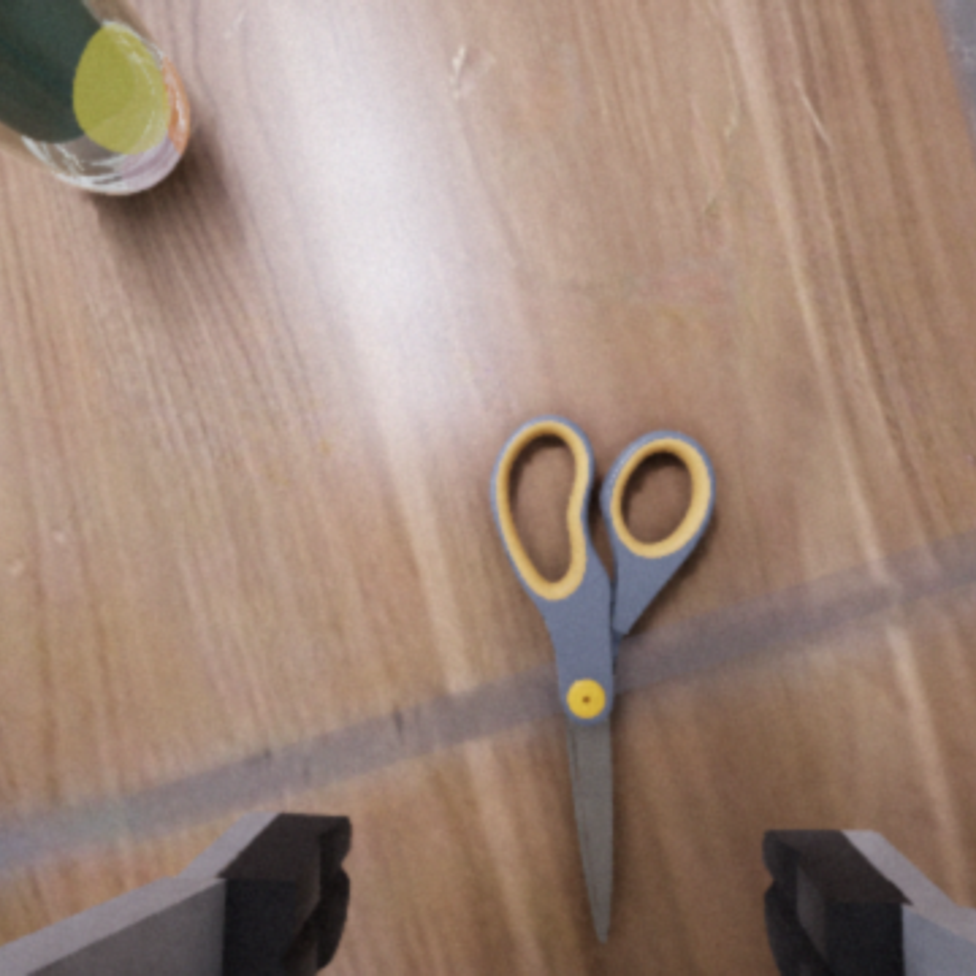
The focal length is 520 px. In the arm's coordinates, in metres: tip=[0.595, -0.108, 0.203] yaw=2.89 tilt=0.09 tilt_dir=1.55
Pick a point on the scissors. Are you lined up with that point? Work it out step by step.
Scissors: pixel (592, 605)
Where the gripper would land: (545, 627)
Gap right in the picture ≈ 0.017 m
Gap up in the picture ≈ 0.012 m
Picture right, in the arm's axes = (cos(yaw), sin(yaw)) = (cos(2.89), sin(2.89)) = (-0.969, 0.249)
Picture up, in the arm's axes = (-sin(yaw), cos(yaw)) = (-0.249, -0.969)
Move = gap right × picture right + gap up × picture up = 0.017 × (-0.969, 0.249) + 0.012 × (-0.249, -0.969) = (-0.019, -0.007) m
Goal = tip + move = (0.595, -0.108) + (-0.019, -0.007) = (0.576, -0.115) m
Distance to move = √((-0.019)² + (-0.007)²) = 0.02025 m
Lined up (within 0.02 m)? 0.02025 ≥ 0.02, so no
